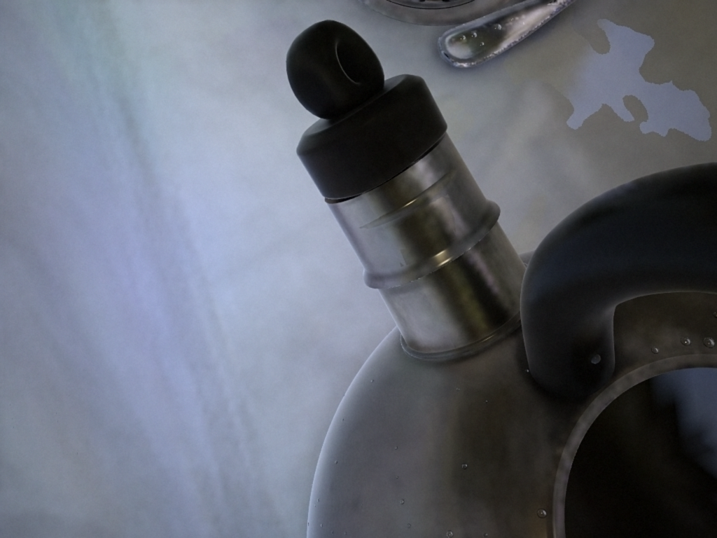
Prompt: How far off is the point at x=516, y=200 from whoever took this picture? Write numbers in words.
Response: Thirty-two centimetres

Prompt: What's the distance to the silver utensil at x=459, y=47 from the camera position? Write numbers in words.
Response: Thirty-five centimetres

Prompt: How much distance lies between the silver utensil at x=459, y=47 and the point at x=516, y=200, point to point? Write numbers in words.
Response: Nine centimetres

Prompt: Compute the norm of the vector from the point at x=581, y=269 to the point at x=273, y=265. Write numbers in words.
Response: Twenty-one centimetres

